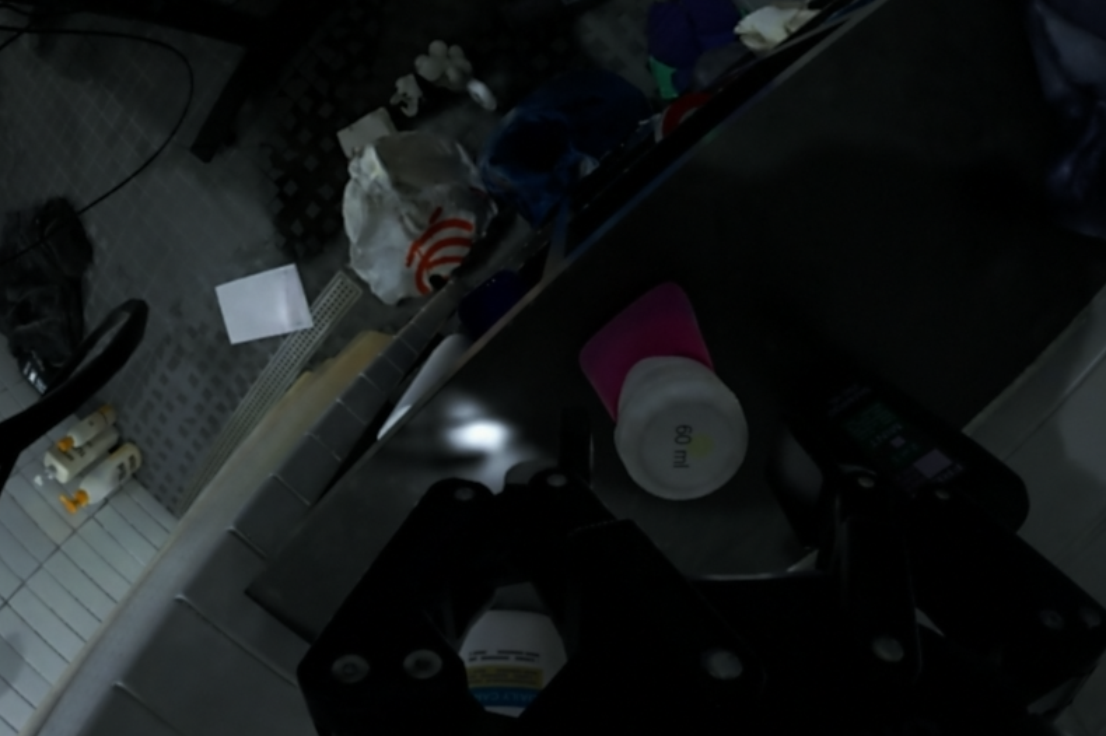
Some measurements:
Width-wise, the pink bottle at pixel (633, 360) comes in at 3.4 cm.
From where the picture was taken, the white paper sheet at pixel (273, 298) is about 115.6 cm away.
